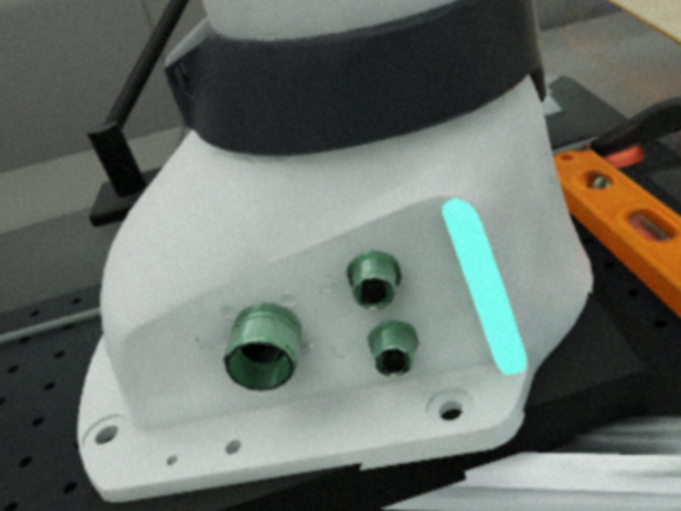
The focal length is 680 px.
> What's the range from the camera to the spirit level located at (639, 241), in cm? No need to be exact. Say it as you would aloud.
Thirty-four centimetres.
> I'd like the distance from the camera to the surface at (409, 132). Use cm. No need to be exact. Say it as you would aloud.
Twenty-one centimetres.
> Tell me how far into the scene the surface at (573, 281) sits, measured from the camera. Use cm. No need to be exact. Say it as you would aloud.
Twenty-seven centimetres.
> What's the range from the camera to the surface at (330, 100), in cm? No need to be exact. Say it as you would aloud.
Twenty centimetres.
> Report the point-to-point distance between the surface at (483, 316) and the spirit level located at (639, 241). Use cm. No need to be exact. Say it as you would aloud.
Fifteen centimetres.
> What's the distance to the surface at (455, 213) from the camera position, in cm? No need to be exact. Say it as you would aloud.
Twenty-one centimetres.
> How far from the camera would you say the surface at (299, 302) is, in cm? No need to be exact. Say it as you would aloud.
Twenty-four centimetres.
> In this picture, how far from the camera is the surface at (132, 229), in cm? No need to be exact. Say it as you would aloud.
Twenty-seven centimetres.
